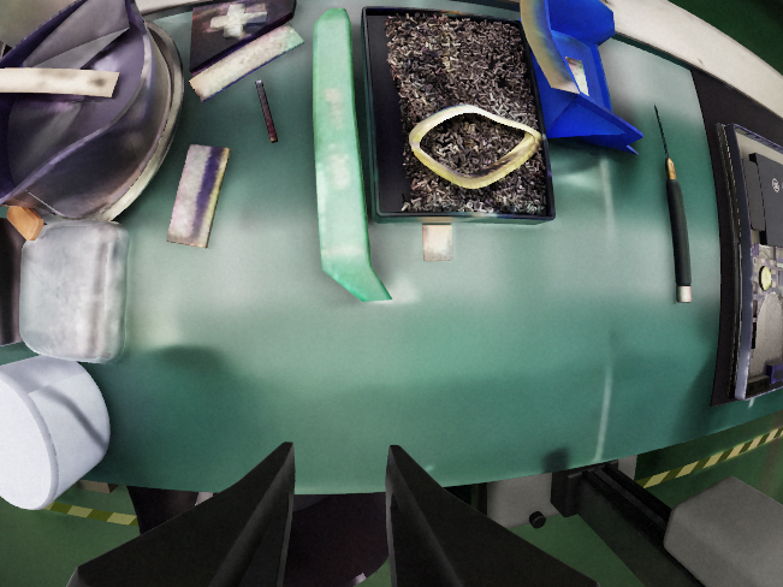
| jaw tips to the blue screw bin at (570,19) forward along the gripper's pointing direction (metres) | 0.16 |
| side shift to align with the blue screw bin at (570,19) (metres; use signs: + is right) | +0.16 |
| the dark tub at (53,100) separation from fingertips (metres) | 0.27 |
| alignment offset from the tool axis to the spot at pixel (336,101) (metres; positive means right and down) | (-0.01, -0.12) |
